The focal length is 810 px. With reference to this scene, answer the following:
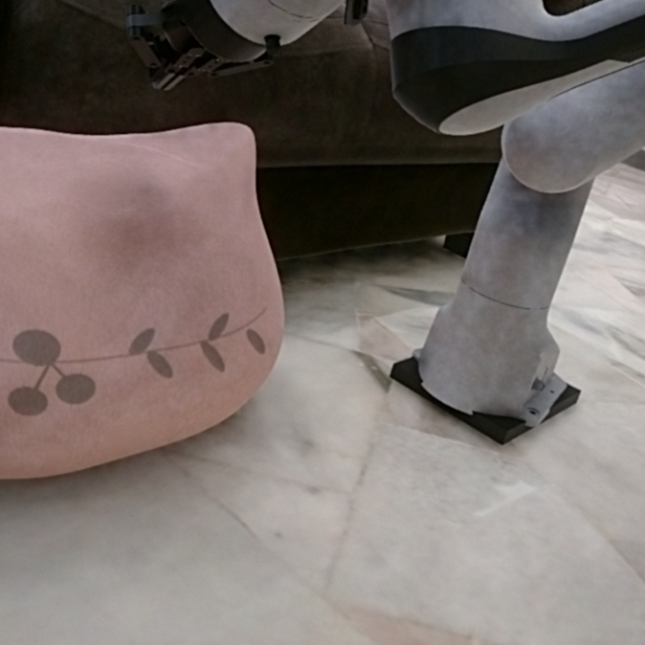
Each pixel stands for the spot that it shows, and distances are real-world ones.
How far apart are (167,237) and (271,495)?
0.855ft

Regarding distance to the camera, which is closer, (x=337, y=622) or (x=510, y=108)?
(x=510, y=108)

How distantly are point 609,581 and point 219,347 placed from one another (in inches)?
16.66

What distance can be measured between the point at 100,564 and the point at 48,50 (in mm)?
440

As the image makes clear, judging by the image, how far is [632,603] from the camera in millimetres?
758

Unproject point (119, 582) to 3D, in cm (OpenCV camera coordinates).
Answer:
(-15.7, 20.0, 63.4)

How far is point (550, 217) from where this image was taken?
927 mm

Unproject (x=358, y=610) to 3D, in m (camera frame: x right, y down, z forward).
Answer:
(0.028, 0.231, 0.668)

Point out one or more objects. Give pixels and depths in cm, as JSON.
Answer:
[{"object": "pink pillow", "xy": [47, 242], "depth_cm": 63.3}]

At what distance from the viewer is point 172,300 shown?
70.4 centimetres

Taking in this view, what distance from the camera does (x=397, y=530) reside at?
0.772m

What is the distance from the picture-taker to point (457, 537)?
2.575 feet

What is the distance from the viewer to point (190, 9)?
1.814 feet

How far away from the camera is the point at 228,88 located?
0.876 meters

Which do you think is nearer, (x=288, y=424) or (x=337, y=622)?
(x=337, y=622)

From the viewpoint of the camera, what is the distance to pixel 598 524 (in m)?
0.860

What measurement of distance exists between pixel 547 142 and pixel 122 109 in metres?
0.418

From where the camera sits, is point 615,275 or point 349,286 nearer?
point 349,286
